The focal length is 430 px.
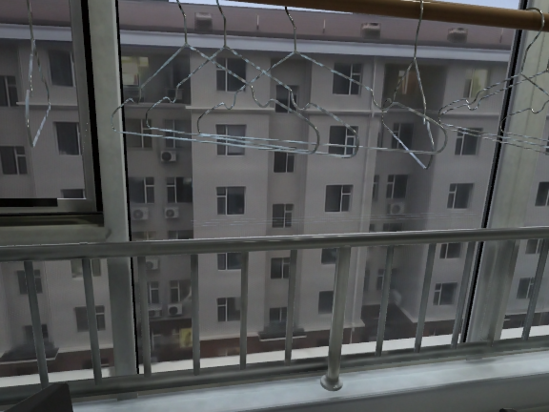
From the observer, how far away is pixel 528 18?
59.8cm

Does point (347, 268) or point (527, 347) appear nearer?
point (347, 268)

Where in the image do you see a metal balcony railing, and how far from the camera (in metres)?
[219,375], 1.228 metres

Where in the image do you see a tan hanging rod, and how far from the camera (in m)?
(462, 11), 0.576 m

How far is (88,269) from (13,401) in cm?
41.5

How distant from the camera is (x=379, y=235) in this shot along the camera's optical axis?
3.927 feet

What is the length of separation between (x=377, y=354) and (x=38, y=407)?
1.338m

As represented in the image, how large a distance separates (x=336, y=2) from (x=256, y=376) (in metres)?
1.039

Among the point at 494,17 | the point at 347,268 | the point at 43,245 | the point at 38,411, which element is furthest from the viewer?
the point at 347,268

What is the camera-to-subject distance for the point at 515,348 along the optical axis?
4.694 feet

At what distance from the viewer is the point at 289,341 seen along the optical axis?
4.066 feet

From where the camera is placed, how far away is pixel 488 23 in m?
0.593

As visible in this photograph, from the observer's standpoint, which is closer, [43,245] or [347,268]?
[43,245]

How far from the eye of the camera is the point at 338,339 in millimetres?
1263

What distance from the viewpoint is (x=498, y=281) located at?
1349 mm

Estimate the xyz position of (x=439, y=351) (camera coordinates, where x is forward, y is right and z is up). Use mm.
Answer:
(1371, 523, -460)

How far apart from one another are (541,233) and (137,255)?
3.824 ft

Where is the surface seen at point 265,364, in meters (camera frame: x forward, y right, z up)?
(1.253, -0.026, -0.459)

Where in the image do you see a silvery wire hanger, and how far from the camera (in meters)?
[30, 92], 0.437 meters

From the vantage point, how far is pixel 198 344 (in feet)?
3.888
